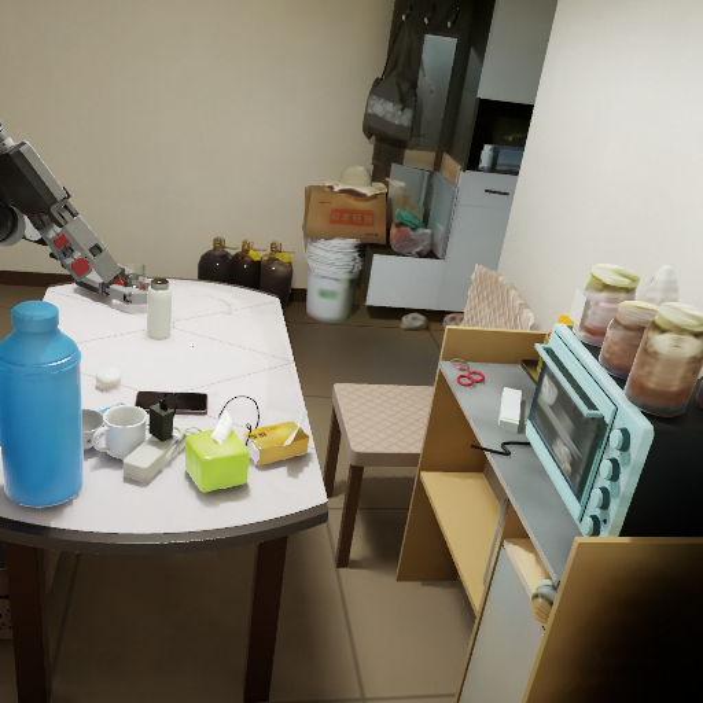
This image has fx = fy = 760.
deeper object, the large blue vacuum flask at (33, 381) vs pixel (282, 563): pixel (282, 563)
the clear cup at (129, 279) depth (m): 2.22
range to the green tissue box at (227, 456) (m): 1.50
